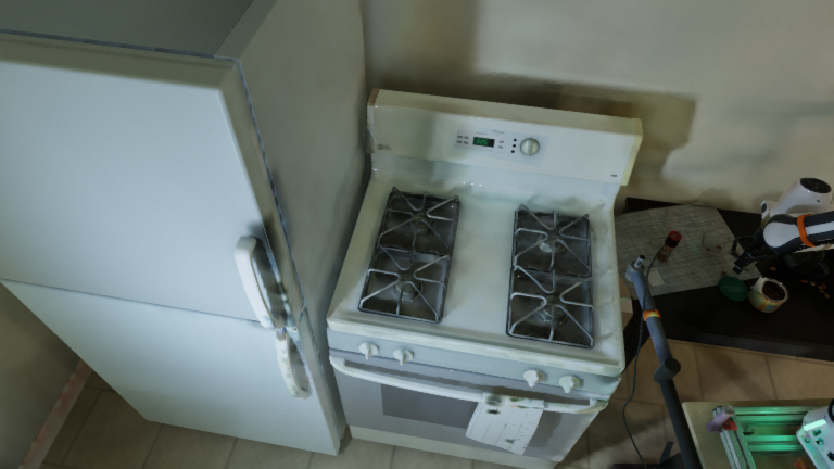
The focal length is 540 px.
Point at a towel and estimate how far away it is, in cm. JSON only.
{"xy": [512, 429], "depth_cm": 153.3}
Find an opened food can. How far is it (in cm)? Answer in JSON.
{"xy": [757, 298], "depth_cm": 161.7}
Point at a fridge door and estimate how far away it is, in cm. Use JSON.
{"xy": [245, 358], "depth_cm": 142.9}
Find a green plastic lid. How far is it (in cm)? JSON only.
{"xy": [725, 289], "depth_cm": 166.9}
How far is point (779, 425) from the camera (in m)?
1.419
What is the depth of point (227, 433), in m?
2.023
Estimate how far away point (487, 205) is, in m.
1.662
